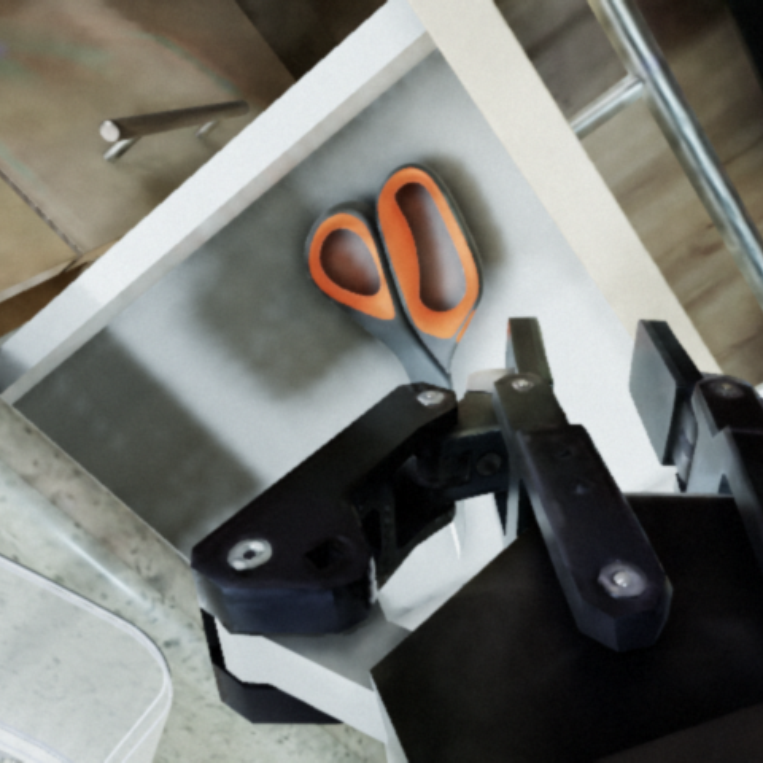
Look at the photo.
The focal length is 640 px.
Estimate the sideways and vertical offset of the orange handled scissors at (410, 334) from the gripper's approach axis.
Left: 5.7 cm, down: 4.3 cm

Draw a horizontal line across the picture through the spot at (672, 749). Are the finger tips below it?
No

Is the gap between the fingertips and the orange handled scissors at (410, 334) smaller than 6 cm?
No

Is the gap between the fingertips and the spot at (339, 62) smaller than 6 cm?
No

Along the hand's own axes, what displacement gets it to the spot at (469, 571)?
Left: 3.0 cm, down: 19.6 cm, forward: 12.2 cm

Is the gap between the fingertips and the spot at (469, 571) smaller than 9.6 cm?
No

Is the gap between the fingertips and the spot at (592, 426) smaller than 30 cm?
Yes

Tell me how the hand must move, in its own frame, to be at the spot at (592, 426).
Right: 3.2 cm, down: 9.8 cm, forward: 12.1 cm

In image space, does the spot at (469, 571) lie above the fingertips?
No

